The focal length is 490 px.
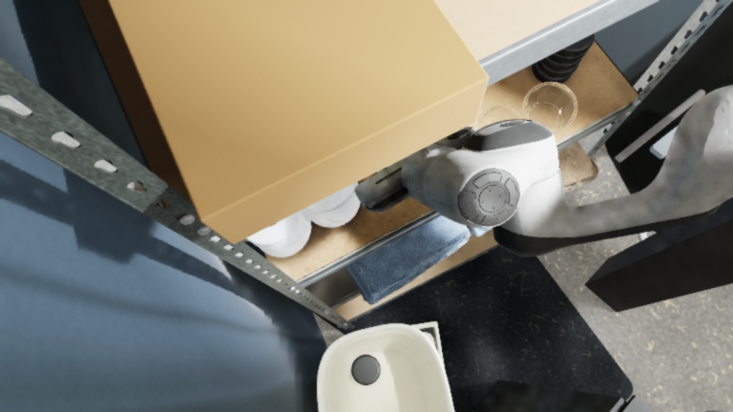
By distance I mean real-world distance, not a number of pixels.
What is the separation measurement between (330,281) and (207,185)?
91.0 cm

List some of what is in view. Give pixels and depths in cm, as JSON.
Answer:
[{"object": "dark grey disc", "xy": [365, 372], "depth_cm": 130.2}, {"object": "folded blue towel", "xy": [439, 253], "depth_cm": 104.2}]

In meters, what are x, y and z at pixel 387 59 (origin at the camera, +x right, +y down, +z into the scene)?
(0.016, -0.114, 0.378)

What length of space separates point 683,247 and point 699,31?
2.094 feet

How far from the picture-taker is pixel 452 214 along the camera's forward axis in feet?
1.862

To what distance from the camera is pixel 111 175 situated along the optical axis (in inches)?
12.65

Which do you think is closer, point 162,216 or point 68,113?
point 68,113

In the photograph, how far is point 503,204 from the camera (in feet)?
1.799

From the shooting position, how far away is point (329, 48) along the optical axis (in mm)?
385

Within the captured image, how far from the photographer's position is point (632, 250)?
5.084ft

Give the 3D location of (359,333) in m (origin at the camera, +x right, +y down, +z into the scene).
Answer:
(-0.017, 0.307, 1.169)

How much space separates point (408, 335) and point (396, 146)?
35.29 inches

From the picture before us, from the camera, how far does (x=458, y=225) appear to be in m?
1.032

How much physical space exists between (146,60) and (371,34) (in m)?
0.183

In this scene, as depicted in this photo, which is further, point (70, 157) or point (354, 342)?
point (354, 342)

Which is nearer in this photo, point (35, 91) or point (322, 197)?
point (35, 91)

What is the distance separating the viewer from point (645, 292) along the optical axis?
1.467 metres

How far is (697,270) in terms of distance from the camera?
1.193 m
